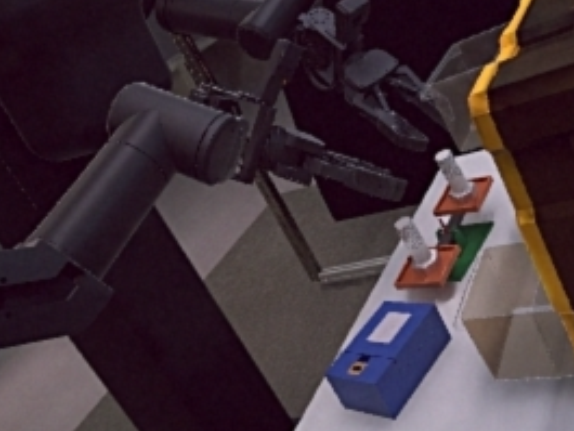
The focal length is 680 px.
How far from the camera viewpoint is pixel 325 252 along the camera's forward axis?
2.666 m

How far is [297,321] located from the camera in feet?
7.577

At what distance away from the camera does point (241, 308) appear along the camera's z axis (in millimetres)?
2600

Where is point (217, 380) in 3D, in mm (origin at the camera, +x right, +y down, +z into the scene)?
(-101, 239, 996)

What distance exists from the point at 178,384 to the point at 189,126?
42.6 centimetres

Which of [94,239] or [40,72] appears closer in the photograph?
[94,239]

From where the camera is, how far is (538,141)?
0.505 m

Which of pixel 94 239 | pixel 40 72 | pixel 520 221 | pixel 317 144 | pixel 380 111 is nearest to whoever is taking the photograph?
pixel 520 221

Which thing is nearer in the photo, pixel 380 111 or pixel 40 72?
pixel 40 72

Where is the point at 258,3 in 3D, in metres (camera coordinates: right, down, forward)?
(-0.044, -0.333, 1.066)

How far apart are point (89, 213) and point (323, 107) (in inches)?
78.92

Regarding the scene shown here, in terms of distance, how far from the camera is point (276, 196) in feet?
7.585

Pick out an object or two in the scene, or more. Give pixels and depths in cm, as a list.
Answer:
- blue box (412, 341): 76.0 cm
- bolt (423, 256): 88.4 cm
- balance scale (462, 237): 95.0 cm

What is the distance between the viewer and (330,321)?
2209 mm

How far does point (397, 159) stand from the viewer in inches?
99.71

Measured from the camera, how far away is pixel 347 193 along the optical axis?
2.739m

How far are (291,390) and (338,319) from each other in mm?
314

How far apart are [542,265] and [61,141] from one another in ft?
1.642
